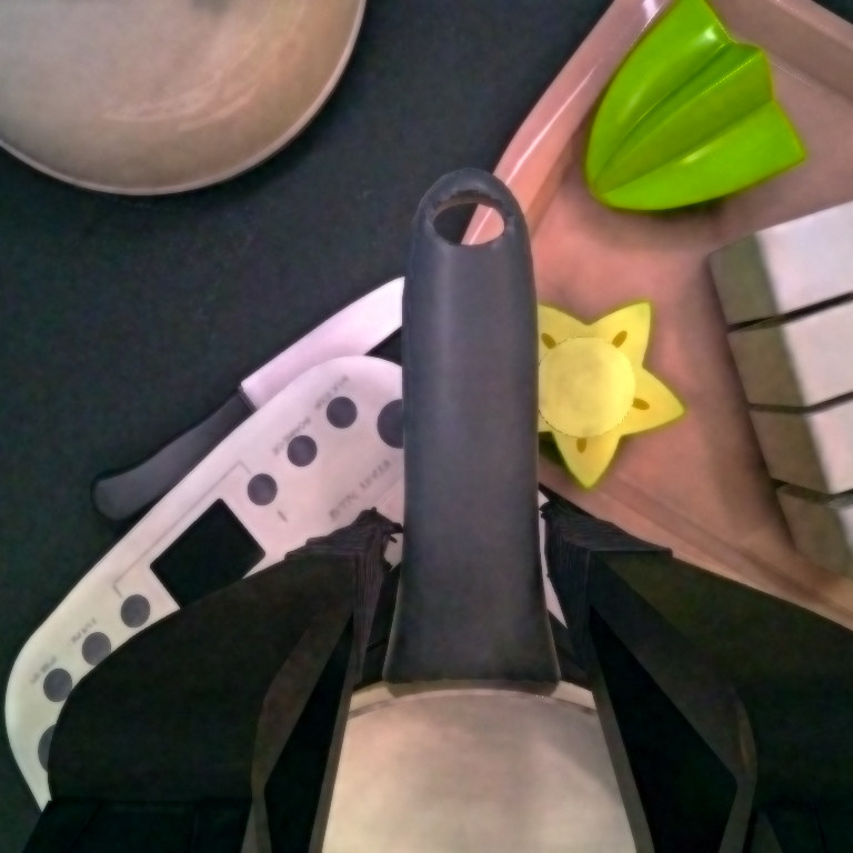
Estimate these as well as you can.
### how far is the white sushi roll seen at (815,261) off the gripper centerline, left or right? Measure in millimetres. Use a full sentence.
The TCP must translate sideways to align with the white sushi roll seen at (815,261), by 84 millimetres to the right.

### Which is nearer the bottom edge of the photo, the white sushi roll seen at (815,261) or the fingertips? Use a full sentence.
The fingertips are nearer the bottom of the photo than the white sushi roll seen at (815,261).

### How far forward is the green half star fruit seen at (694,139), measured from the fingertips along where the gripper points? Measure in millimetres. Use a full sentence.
The gripper's remaining advance to be level with the green half star fruit seen at (694,139) is 76 millimetres.

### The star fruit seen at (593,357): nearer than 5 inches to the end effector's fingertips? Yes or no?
yes

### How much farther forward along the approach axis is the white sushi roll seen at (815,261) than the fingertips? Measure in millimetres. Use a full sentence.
In the pointing direction, the distance still to close between the jaws and the white sushi roll seen at (815,261) is 58 millimetres.

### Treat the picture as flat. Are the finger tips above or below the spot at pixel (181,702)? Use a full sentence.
In the picture, the finger tips are above the spot at pixel (181,702).

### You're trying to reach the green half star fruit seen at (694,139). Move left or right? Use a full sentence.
From the hand's current position, the green half star fruit seen at (694,139) is to the right.

